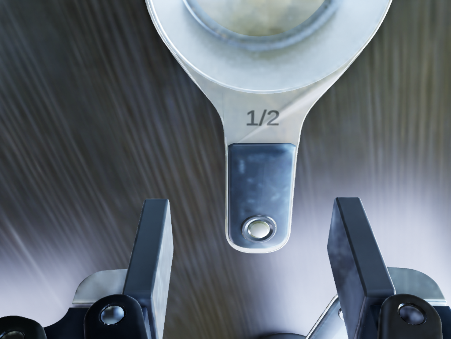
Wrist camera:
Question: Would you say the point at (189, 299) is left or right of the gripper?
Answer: Left

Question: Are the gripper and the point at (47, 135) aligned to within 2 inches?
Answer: No

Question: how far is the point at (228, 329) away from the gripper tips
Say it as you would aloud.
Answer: Six inches

